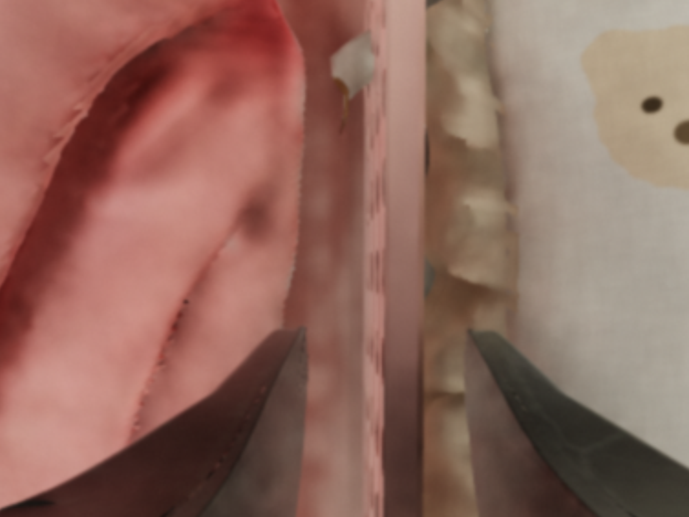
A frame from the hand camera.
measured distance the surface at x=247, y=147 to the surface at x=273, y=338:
1.5 inches
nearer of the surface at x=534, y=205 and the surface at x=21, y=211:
The surface at x=21, y=211
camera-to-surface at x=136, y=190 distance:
5.5 inches
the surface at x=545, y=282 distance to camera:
5.6 inches
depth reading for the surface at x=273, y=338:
4.9 inches
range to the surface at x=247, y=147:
5.5 inches
